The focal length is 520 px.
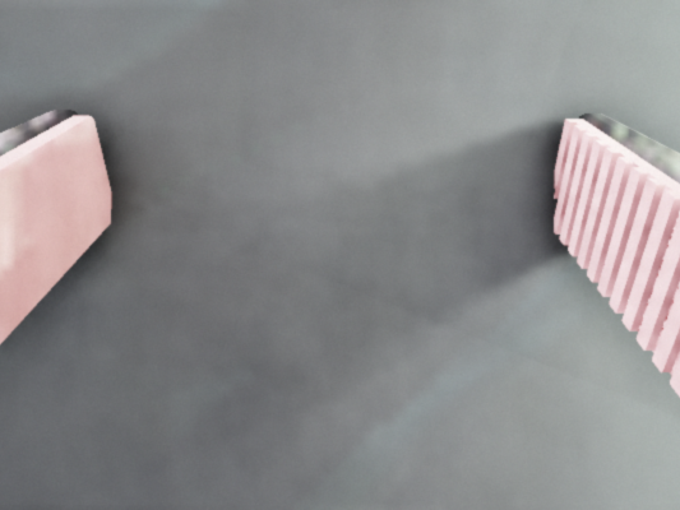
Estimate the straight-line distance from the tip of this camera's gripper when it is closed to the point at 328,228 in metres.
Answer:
0.021

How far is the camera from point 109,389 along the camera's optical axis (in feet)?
0.318

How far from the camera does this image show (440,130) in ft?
0.307

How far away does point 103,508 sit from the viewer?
9.9cm

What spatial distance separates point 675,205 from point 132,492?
0.100 metres

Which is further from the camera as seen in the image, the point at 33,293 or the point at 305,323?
the point at 305,323

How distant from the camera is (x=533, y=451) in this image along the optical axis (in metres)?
0.094

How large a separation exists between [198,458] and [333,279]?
0.136ft

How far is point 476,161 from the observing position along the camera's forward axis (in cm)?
9.4

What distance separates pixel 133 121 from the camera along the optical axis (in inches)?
3.82

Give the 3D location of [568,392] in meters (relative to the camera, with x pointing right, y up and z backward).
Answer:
(0.042, -0.025, -0.094)

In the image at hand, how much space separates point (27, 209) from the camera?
0.072 meters

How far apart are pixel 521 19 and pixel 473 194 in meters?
0.032

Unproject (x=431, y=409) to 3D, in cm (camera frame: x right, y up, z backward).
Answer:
(1.7, -2.8, -9.4)

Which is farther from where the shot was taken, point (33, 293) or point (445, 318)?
point (445, 318)

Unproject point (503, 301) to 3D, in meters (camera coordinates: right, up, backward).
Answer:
(0.030, -0.009, -0.095)

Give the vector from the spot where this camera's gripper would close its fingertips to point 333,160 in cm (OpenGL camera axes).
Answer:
(0.0, -0.5, 1.3)

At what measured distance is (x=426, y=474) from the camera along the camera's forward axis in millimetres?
95

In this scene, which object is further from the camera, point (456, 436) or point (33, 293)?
point (456, 436)

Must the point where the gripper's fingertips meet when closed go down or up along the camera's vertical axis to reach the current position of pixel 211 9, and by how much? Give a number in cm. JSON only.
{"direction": "up", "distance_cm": 2.2}

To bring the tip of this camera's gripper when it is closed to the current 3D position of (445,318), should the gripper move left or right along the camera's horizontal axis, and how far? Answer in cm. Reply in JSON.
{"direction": "right", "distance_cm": 2.1}

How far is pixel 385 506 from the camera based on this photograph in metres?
0.095

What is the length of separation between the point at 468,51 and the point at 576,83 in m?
0.020

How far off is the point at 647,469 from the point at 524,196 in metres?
0.055

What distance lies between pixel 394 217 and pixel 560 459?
5.4 cm
